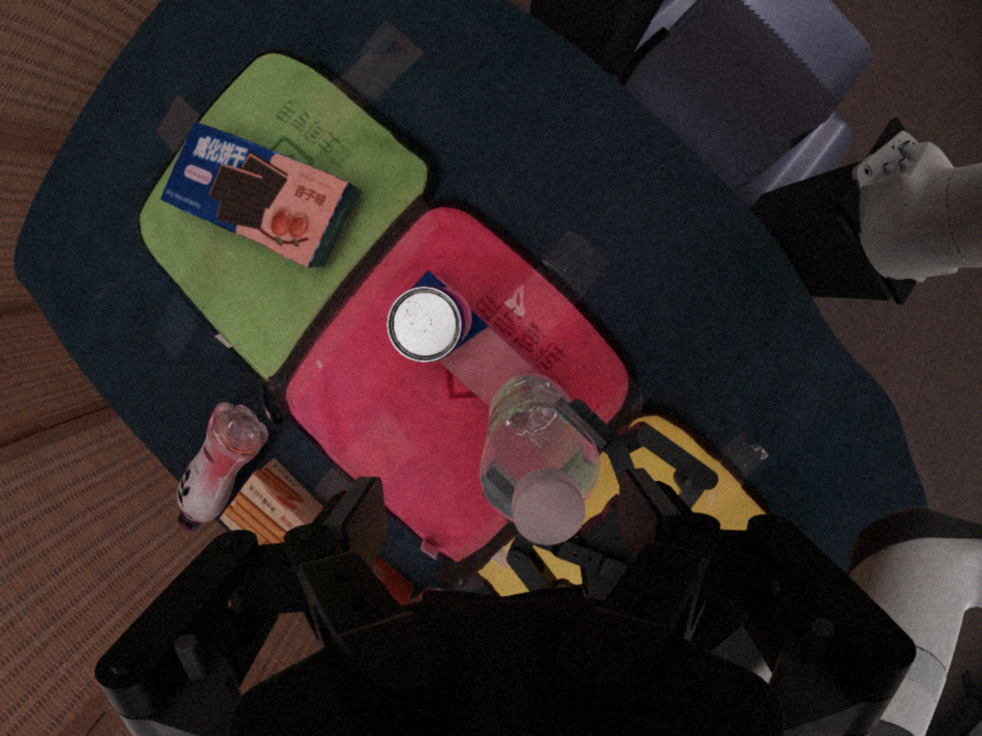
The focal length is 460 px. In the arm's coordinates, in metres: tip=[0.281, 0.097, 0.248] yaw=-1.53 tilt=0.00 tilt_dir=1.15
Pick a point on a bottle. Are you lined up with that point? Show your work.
Bottle: pixel (198, 484)
Going straight down, the gripper lands at: (500, 369)
Error right in the picture ≈ -0.337 m
Error up in the picture ≈ -0.116 m
Picture right, in the arm's axes = (cos(yaw), sin(yaw)) = (cos(-1.53), sin(-1.53)) = (0.041, -0.999)
Picture up, in the arm's axes = (-sin(yaw), cos(yaw)) = (0.999, 0.041)
Move = error right · picture right + error up · picture up = -0.337 · (0.041, -0.999) + (-0.116) · (0.999, 0.041) = (-0.130, 0.332) m
Goal = tip + move = (0.281, 0.097) + (-0.130, 0.332) = (0.151, 0.429) m
Distance to move = √((-0.130)² + 0.332²) = 0.357 m
Lined up (within 0.02 m)? 0.357 ≥ 0.02, so no
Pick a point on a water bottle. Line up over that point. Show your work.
Water bottle: pixel (508, 449)
Going straight down, the gripper lands at: (500, 369)
Error right in the picture ≈ 0.004 m
Error up in the picture ≈ -0.012 m
Picture right, in the arm's axes = (cos(yaw), sin(yaw)) = (cos(-1.53), sin(-1.53)) = (0.041, -0.999)
Picture up, in the arm's axes = (-sin(yaw), cos(yaw)) = (0.999, 0.041)
Move = error right · picture right + error up · picture up = 0.004 · (0.041, -0.999) + (-0.012) · (0.999, 0.041) = (-0.012, -0.004) m
Goal = tip + move = (0.281, 0.097) + (-0.012, -0.004) = (0.269, 0.093) m
Distance to move = √((-0.012)² + (-0.004)²) = 0.013 m
Already lined up (within 0.02 m)? 0.013 < 0.02, so yes
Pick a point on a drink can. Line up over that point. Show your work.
Drink can: pixel (427, 311)
Going straight down, the gripper lands at: (500, 369)
Error right in the picture ≈ -0.048 m
Error up in the picture ≈ 0.057 m
Picture right, in the arm's axes = (cos(yaw), sin(yaw)) = (cos(-1.53), sin(-1.53)) = (0.041, -0.999)
Picture up, in the arm's axes = (-sin(yaw), cos(yaw)) = (0.999, 0.041)
Move = error right · picture right + error up · picture up = -0.048 · (0.041, -0.999) + 0.057 · (0.999, 0.041) = (0.055, 0.050) m
Goal = tip + move = (0.281, 0.097) + (0.055, 0.050) = (0.336, 0.147) m
Distance to move = √(0.055² + 0.050²) = 0.074 m
Already lined up (within 0.02 m)? 0.074 ≥ 0.02, so no
